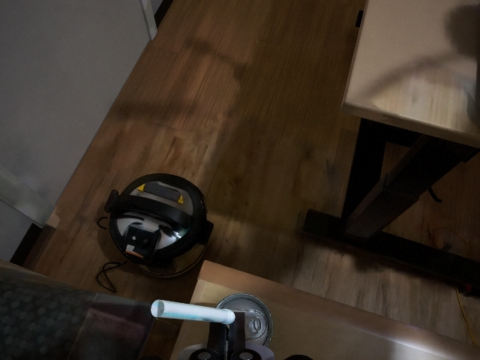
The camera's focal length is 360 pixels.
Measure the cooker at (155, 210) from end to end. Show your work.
Physical span ≈ 33.2 cm
Edge pixels: (144, 175), (177, 275)
Span in pixels = √((177 - 144)² + (275 - 175)²) = 105 px
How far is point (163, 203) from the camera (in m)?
0.971
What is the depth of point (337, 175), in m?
1.336
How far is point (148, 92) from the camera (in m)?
1.483
